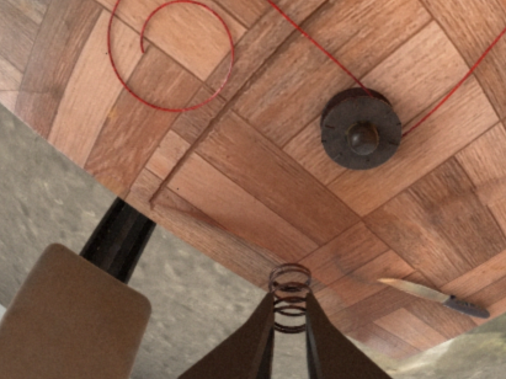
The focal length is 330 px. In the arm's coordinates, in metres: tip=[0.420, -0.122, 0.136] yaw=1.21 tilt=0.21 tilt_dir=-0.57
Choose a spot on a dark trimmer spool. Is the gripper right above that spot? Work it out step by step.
Dark trimmer spool: pixel (369, 131)
Going straight down, the gripper lands at: (300, 158)
Error right in the image ≈ 0.046 m
Error up in the image ≈ 0.041 m
Image right, in the arm's axes = (cos(yaw), sin(yaw)) = (cos(1.21), sin(1.21)) = (0.353, 0.936)
Image up, in the arm's axes = (-sin(yaw), cos(yaw)) = (-0.936, 0.353)
Move = error right × image right + error up × image up = 0.046 × (0.353, 0.936) + 0.041 × (-0.936, 0.353) = (-0.022, 0.058) m
Goal = tip + move = (0.420, -0.122) + (-0.022, 0.058) = (0.398, -0.064) m
Length of the move = √((-0.022)² + 0.058²) = 0.062 m
Lined up (within 0.02 m)? 0.062 ≥ 0.02, so no
